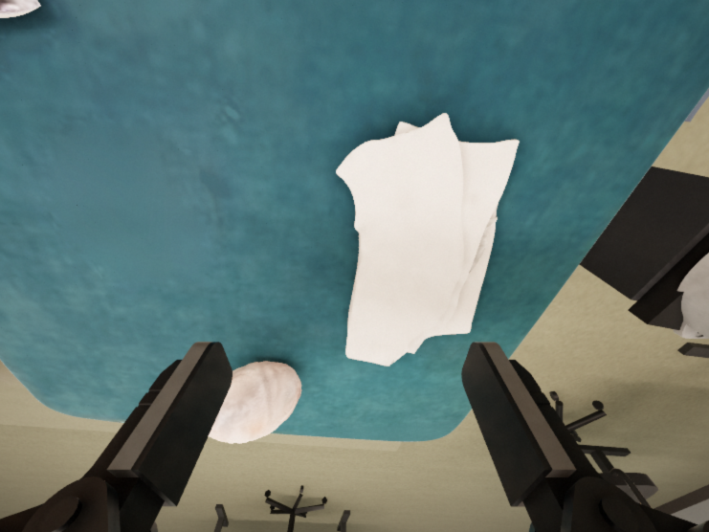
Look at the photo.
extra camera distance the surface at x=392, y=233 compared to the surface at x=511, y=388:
165 mm
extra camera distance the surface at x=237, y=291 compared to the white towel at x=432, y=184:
85 mm
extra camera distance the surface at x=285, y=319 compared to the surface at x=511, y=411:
255 mm
